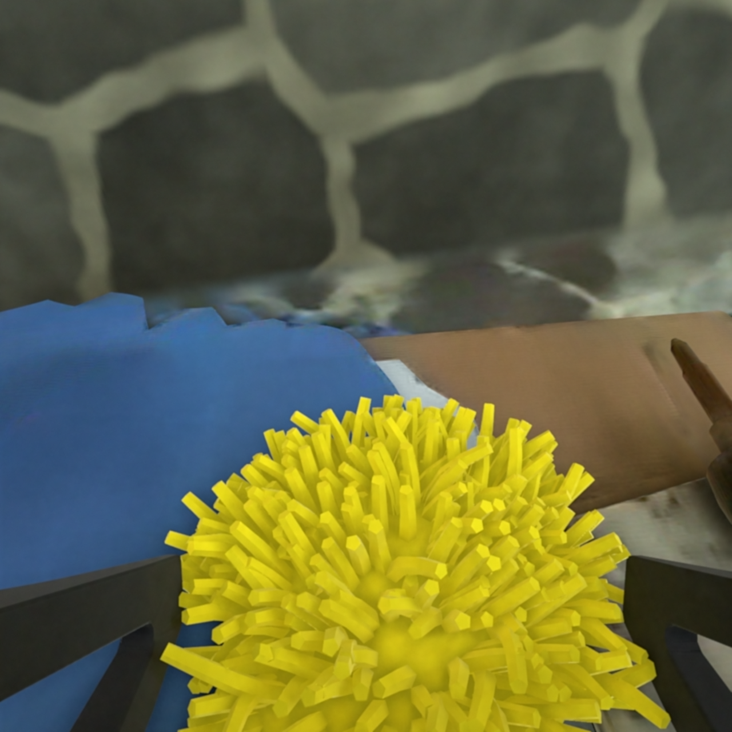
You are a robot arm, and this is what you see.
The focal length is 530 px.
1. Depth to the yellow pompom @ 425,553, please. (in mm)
approximately 107 mm
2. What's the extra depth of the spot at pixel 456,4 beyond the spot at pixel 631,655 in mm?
approximately 155 mm
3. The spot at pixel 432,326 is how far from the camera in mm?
approximately 377 mm
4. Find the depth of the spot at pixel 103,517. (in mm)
approximately 142 mm
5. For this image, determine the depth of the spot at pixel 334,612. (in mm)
approximately 87 mm
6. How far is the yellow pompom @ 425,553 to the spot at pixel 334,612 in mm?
approximately 27 mm
